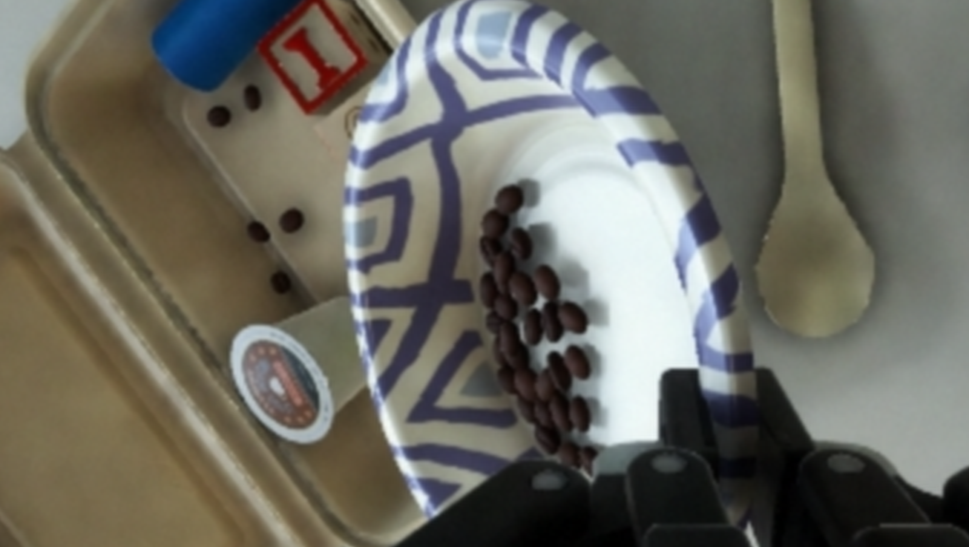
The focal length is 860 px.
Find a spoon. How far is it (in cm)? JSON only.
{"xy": [809, 223], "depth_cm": 29.0}
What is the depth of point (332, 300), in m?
0.350
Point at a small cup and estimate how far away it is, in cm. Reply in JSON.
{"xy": [306, 361], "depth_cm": 31.2}
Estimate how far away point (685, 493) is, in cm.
11.3
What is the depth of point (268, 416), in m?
0.337
